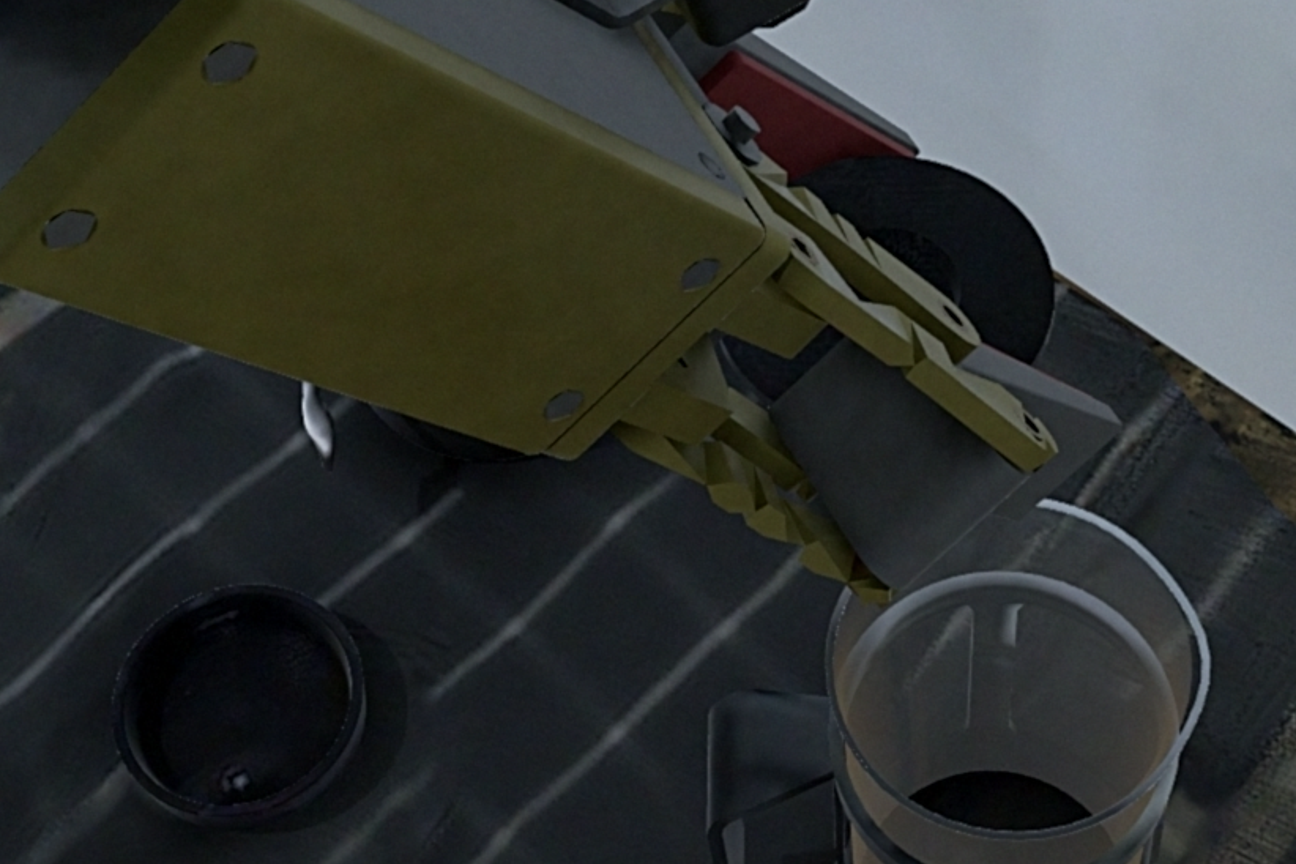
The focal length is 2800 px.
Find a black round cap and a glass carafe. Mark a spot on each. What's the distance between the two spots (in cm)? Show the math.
Black round cap: at (234, 689), depth ≈ 69.3 cm
Glass carafe: at (960, 713), depth ≈ 63.9 cm
Difference across the image ≈ 17.7 cm
Depth difference = 69.3 - 63.9 = 5.4 cm
Distance = √(difference across the image² + depth difference²) = √(17.7² + 5.4²) = 18.5 cm
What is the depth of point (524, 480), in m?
0.726
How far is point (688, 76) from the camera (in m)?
0.385
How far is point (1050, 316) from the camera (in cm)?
43.2
